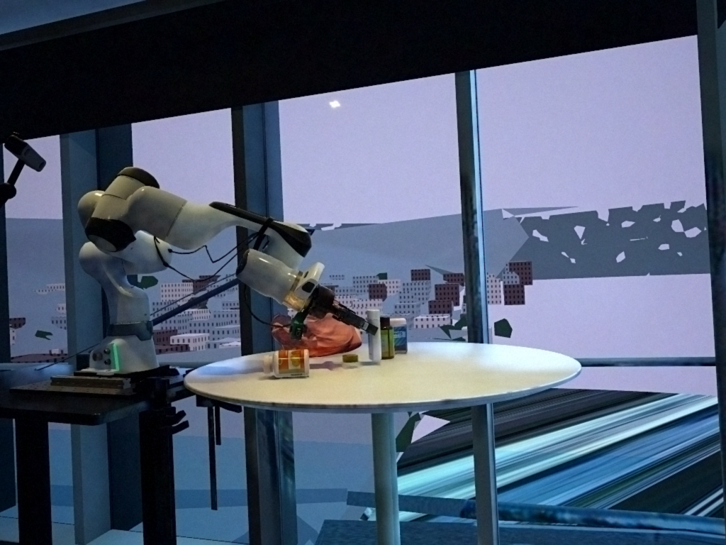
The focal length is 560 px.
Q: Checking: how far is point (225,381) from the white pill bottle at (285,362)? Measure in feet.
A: About 0.4 ft.
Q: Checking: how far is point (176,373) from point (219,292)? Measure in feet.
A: About 1.6 ft.
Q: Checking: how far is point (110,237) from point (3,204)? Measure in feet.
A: About 0.7 ft.
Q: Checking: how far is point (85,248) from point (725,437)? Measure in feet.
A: About 7.1 ft.
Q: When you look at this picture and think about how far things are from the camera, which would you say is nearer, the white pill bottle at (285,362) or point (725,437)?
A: The white pill bottle at (285,362).
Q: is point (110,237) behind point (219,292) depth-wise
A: No.
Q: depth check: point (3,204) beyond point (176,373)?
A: No.
